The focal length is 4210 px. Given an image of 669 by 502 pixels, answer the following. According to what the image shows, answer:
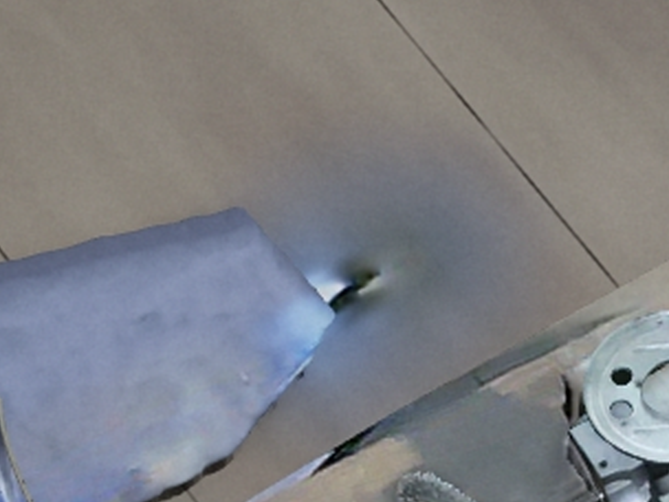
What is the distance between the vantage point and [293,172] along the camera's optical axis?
488.5 cm

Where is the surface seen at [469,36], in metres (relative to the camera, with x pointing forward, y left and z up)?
(4.925, -0.158, 0.251)

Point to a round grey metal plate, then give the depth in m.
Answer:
(661, 340), 4.391 m

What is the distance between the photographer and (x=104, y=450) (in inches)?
184.58

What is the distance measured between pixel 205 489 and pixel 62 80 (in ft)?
1.738

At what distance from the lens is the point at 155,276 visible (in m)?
4.735

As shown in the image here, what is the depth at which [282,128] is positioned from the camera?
4903 millimetres

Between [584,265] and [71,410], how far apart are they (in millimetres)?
617

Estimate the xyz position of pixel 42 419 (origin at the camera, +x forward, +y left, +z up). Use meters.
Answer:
(4.688, 0.325, -0.188)

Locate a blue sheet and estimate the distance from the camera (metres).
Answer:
[214, 340], 4.723 metres

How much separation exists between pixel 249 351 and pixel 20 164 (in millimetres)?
393

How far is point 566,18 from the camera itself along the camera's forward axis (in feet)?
16.157

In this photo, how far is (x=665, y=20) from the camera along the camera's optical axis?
16.129ft

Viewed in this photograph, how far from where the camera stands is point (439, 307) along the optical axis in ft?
15.821

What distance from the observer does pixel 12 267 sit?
4.790 meters

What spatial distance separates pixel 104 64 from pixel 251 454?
1.672 ft
